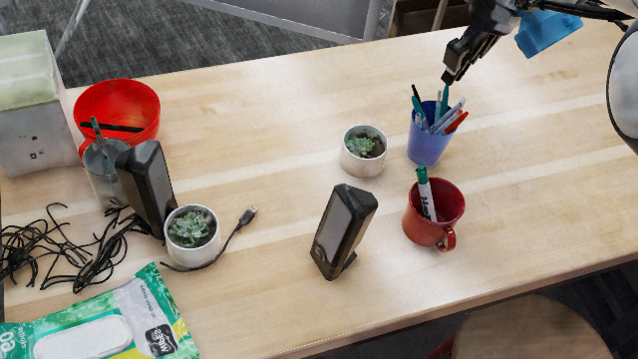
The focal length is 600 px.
What distance is point (308, 86) from the camera at? A rough figure will do.

About 116 centimetres

What distance is the black speaker at (344, 207) from the camera at? A rough figure will do.

About 80 centimetres

What distance is point (616, 163) from the camera at? A rough figure will do.

About 111 centimetres

What distance is point (397, 39) from the camera at? A rough figure will do.

About 126 centimetres

What distance is point (488, 93) from the camera at? A rough figure will do.

About 119 centimetres

What distance is point (55, 131) from the camera at? A rough figure will do.

About 92 centimetres

Tell me how far into the scene point (541, 138) sits, measured from the camera. A rough figure will do.

About 113 centimetres

Give the depth of point (414, 100) relative to the camera. A rough figure will do.

About 99 centimetres

